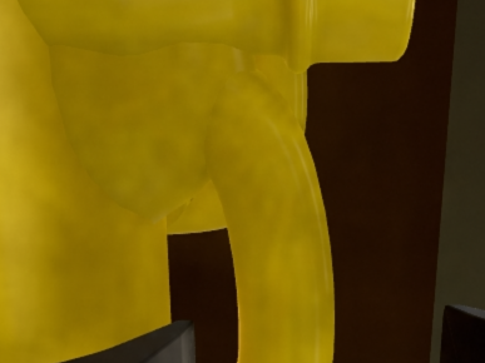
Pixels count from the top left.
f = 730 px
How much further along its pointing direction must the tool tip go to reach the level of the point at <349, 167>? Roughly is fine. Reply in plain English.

Around 15 inches forward.

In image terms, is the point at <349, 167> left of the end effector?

No.

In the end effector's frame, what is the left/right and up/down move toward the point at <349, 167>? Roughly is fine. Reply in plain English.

Move the gripper 2 inches right and 3 inches down.

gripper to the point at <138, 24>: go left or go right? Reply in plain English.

The answer is left.

